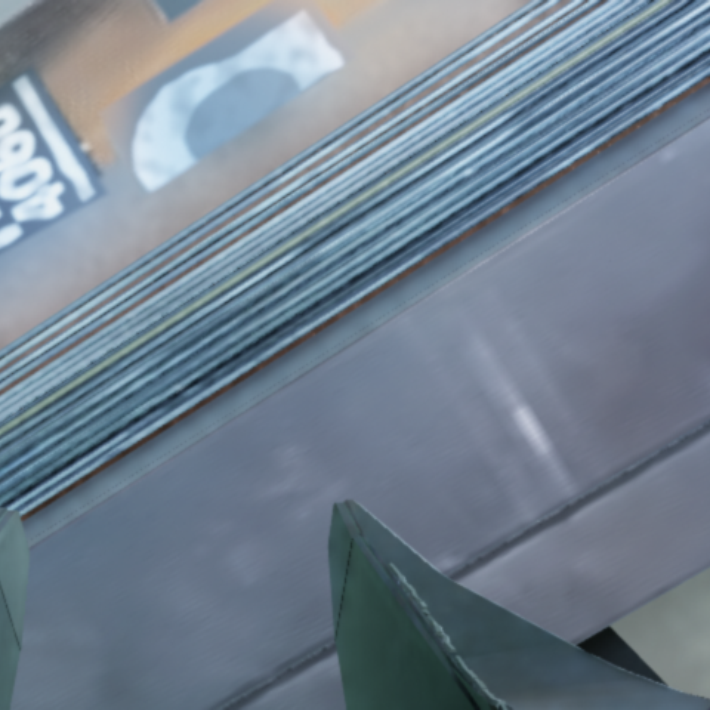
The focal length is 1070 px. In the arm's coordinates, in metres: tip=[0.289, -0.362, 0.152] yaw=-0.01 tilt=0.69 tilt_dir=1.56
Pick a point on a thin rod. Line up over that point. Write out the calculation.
Thin rod: pixel (608, 133)
Where the gripper would land: (194, 348)
Gap right in the picture: about 0.120 m
Gap up in the picture: about 0.061 m
Picture right, in the arm's axes = (cos(yaw), sin(yaw)) = (cos(-0.01), sin(-0.01)) = (1.000, -0.010)
Picture up, in the arm's axes = (-sin(yaw), cos(yaw)) = (0.010, 1.000)
Move = gap right * picture right + gap up * picture up = 0.120 * (1.000, -0.010) + 0.061 * (0.010, 1.000) = (0.121, 0.060) m
Target = tip + move = (0.289, -0.362) + (0.121, 0.060) = (0.410, -0.302) m
Length of the move = sqrt(0.121^2 + 0.060^2) = 0.135 m
Already lined up (within 0.02 m)? 0.135 >= 0.02, so no
